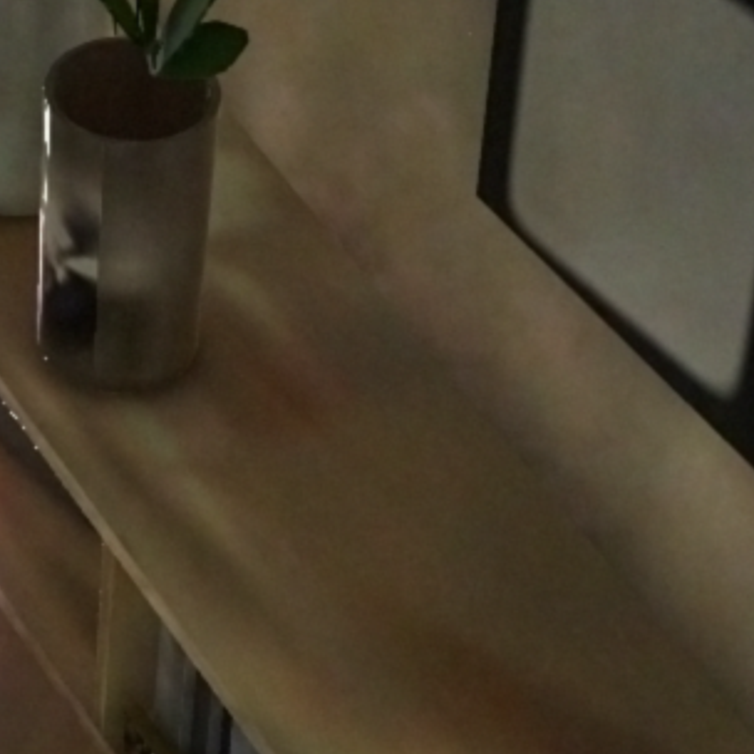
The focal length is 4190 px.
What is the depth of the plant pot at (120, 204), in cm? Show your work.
Physical span: about 10.8 cm
Opposite edges: (42, 153), (213, 181)
Apparent span = sqrt((213 - 42)^2 + (181 - 153)^2) = 173 px
Depth = focal length * physical span / apparent span = 4190 * 10.8 / 173 = 261.6 cm
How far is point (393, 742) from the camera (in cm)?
248.3
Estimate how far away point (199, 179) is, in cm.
259.2
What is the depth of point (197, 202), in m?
2.604
